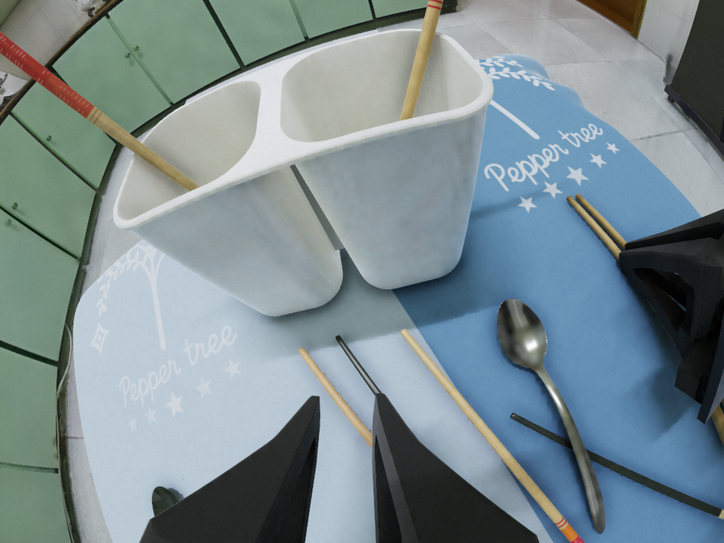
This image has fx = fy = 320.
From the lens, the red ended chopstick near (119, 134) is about 10.8 cm away.
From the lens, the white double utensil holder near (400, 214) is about 12.4 cm away.
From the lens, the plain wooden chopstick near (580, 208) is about 18.1 cm away.
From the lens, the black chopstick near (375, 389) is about 16.7 cm away.
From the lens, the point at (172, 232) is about 10.7 cm away.
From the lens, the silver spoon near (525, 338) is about 16.2 cm away.
